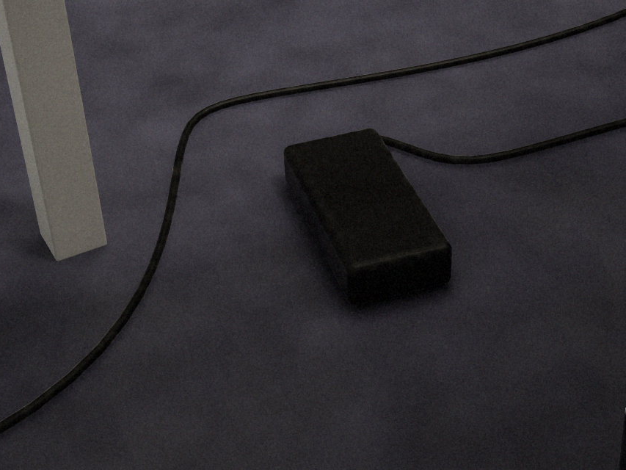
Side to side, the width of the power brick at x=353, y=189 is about 3.1 inches.
